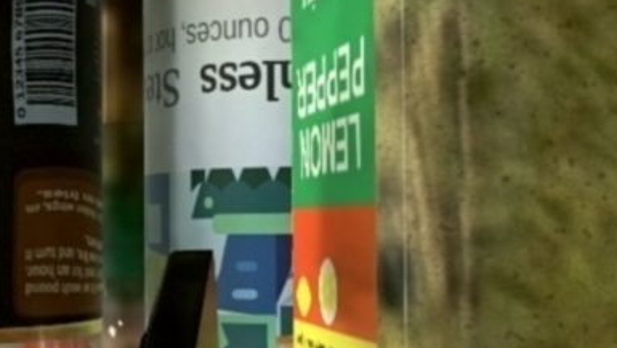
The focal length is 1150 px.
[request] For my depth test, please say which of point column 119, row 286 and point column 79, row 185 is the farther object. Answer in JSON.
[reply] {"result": "point column 119, row 286"}
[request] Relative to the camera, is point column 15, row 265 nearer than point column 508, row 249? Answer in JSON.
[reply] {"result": false}
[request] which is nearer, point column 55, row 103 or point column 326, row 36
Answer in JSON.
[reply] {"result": "point column 326, row 36"}
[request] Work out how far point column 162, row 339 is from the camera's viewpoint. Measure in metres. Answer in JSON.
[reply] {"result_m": 0.129}
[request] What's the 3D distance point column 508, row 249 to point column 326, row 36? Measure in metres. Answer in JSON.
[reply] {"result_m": 0.044}
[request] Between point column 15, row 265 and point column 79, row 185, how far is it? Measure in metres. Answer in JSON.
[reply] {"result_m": 0.022}
